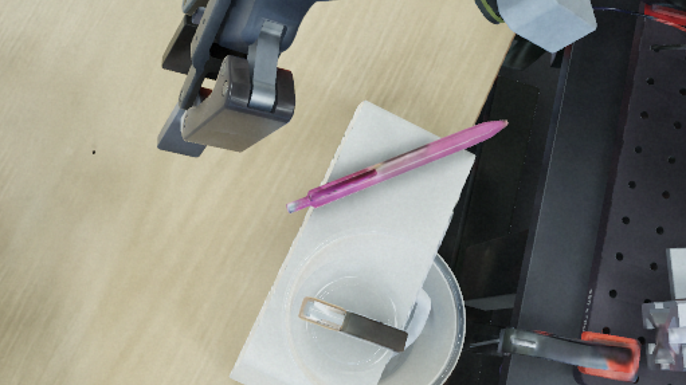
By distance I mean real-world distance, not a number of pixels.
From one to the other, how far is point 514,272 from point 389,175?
614 millimetres

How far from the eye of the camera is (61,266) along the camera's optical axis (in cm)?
54.8

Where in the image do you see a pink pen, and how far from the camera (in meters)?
(318, 192), 0.516 meters

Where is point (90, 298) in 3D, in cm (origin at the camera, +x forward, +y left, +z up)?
(54.8, 15.2, -6.4)

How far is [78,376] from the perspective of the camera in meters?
0.539

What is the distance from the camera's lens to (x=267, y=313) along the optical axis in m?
0.512

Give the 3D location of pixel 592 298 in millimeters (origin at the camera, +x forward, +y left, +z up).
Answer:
(609, -165, -70)

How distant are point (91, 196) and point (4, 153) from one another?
5.8cm

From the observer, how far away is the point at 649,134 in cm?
63.5

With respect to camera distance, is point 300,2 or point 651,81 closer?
point 300,2

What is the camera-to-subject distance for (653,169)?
63.2 centimetres

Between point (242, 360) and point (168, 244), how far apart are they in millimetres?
97

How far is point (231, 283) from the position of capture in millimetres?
565

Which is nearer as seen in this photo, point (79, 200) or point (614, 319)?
point (79, 200)

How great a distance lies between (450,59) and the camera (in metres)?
0.618

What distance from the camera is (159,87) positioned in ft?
1.892

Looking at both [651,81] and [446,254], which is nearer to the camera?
[651,81]

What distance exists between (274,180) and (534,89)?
0.879m
